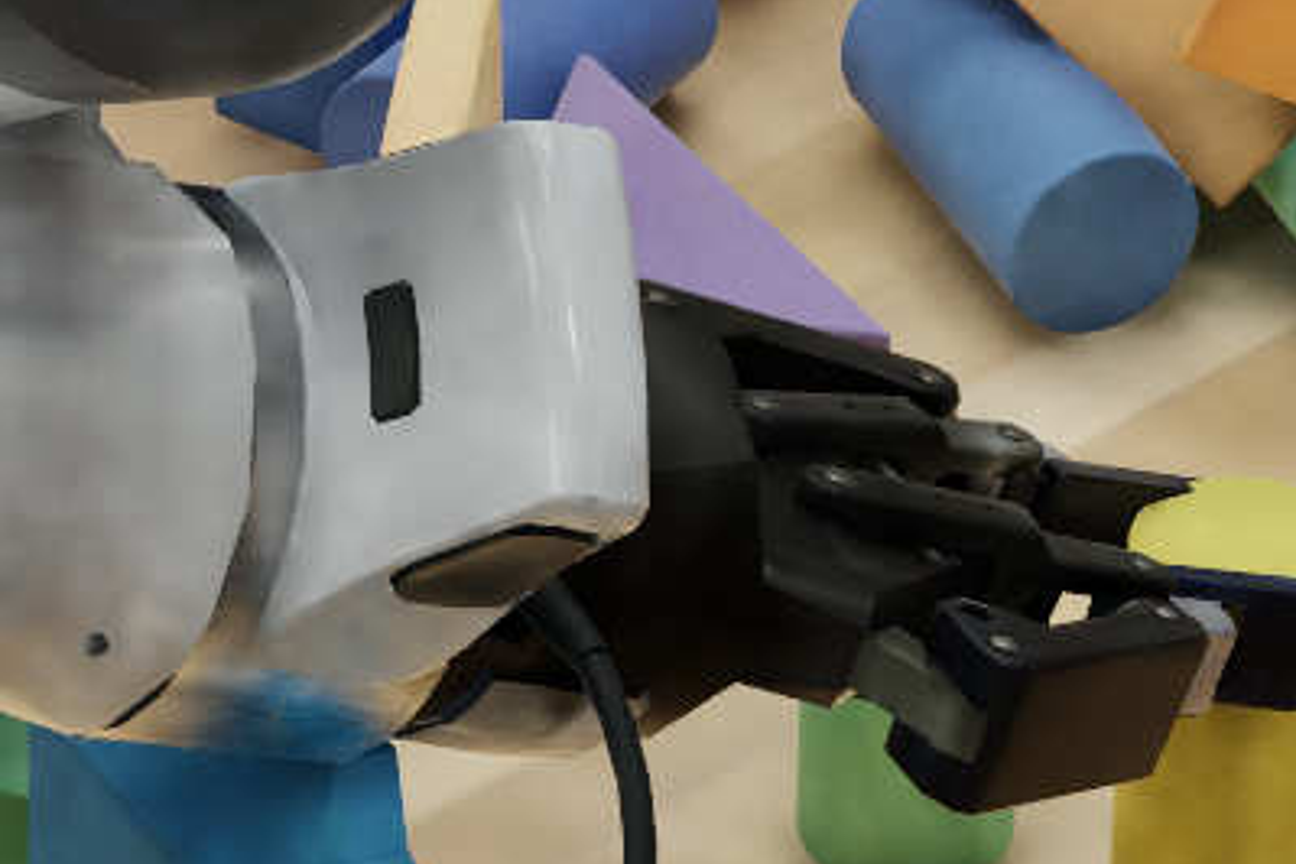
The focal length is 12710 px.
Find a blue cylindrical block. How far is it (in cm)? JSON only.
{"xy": [911, 63], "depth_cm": 233.0}
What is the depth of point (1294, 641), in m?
2.07
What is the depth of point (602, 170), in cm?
192.1
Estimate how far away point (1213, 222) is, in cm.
234.7
